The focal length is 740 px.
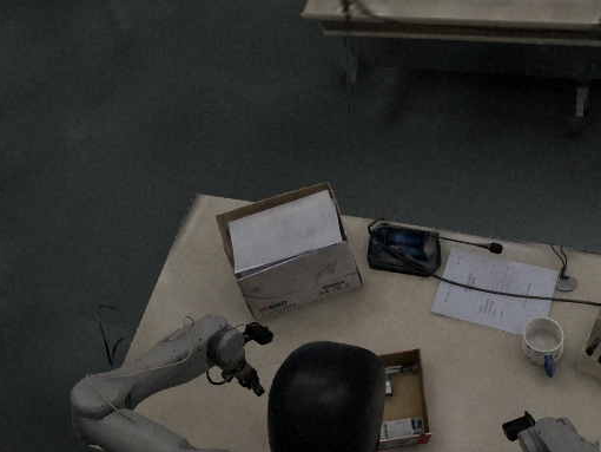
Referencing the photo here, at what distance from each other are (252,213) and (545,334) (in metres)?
0.861

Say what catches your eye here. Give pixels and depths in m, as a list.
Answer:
- cardboard box (282,290): 2.032 m
- white paper sheet (446,299): 2.013 m
- white mug (545,347): 1.866 m

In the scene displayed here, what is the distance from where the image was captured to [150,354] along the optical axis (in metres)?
1.547

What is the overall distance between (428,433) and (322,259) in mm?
523

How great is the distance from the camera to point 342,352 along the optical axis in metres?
1.058

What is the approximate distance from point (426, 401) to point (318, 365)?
854 mm

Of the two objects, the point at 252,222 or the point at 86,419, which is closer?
the point at 86,419

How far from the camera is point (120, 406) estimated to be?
4.730 feet

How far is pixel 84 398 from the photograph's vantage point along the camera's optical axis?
55.66 inches

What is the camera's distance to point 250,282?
196.3 centimetres

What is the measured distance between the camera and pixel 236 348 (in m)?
1.650

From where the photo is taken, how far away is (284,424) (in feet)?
3.254

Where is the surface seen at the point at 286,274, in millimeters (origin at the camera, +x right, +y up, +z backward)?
(-36, -130, -1981)

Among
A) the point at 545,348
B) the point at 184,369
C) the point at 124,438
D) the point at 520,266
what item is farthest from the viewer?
the point at 520,266

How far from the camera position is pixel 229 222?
2.097 metres

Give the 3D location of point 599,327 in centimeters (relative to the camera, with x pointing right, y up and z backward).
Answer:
(74.1, -25.2, -180.9)

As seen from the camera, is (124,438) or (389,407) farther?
(389,407)

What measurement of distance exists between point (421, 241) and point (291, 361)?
1111 mm
